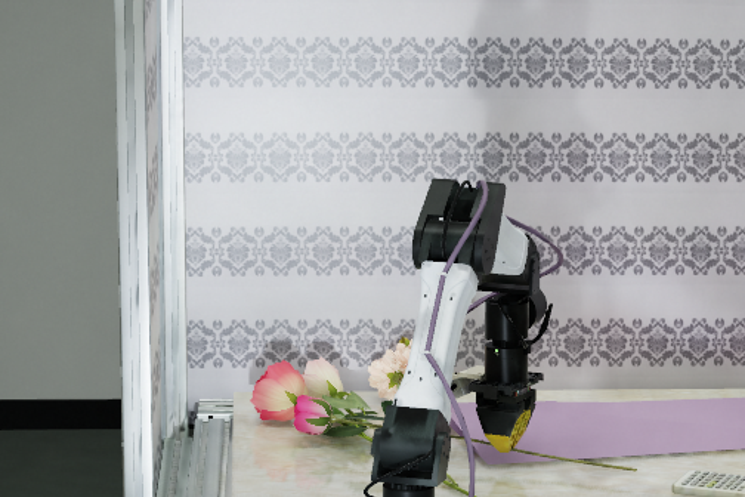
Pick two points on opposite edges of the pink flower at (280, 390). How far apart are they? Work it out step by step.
Real size ≈ 8.3 cm
Endpoints: (263, 419), (294, 369)
Size in pixels = sqrt((294 - 263)^2 + (419 - 369)^2) = 59 px
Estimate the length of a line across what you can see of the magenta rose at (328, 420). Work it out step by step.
Real size ≈ 10.0 cm
Endpoints: (294, 410), (365, 431)
Size in pixels = sqrt((365 - 294)^2 + (431 - 410)^2) = 74 px
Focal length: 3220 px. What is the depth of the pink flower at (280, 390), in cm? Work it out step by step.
Depth = focal length * real size / size in pixels = 3220 * 8.3 / 59 = 453.0 cm
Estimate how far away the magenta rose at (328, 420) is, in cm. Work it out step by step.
Depth = focal length * real size / size in pixels = 3220 * 10.0 / 74 = 435.1 cm
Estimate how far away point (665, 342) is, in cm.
464.8
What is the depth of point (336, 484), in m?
4.145
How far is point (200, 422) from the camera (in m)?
4.493
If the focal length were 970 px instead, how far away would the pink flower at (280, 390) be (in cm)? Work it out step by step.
Depth = focal length * real size / size in pixels = 970 * 8.3 / 59 = 136.5 cm
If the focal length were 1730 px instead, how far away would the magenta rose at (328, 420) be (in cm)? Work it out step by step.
Depth = focal length * real size / size in pixels = 1730 * 10.0 / 74 = 233.8 cm
